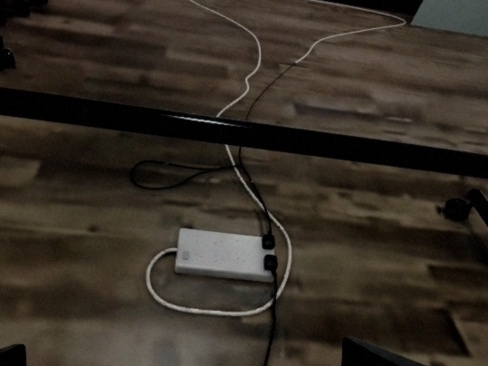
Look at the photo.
Q: Fingertips: closer than 90 cm to the surface at (334, 141)? Write 1 for yes and 0 for no.
A: 1
Q: So is the surface at (100, 118) left of the fingers, or right of them? Tell me briefly.
A: Left, judging by the image.
Q: How would the gripper need to translate, in its own coordinates, for its tips to touch the surface at (331, 138)? Reply in plain English.
A: Approximately 15.0 cm to the right, 5.0 cm up and 32.9 cm forward.
Q: what is distance of the surface at (100, 118) to the camera
Tell me briefly.
A: Close to 40.2 cm.
